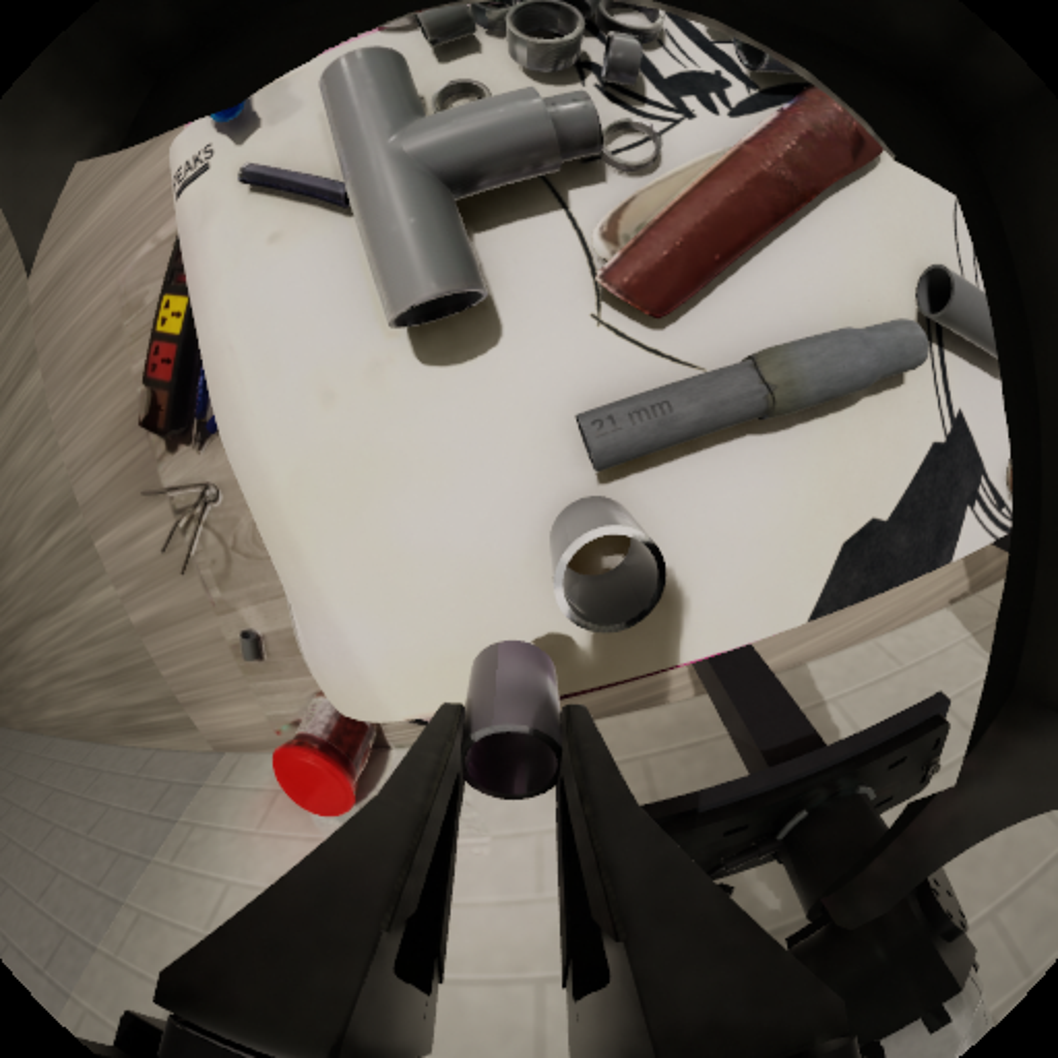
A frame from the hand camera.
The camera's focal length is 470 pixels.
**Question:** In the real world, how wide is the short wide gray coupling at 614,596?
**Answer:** 34 mm.

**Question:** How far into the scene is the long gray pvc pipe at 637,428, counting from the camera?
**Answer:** 145 mm.

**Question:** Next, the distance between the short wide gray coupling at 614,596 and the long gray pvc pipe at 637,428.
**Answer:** 58 mm.

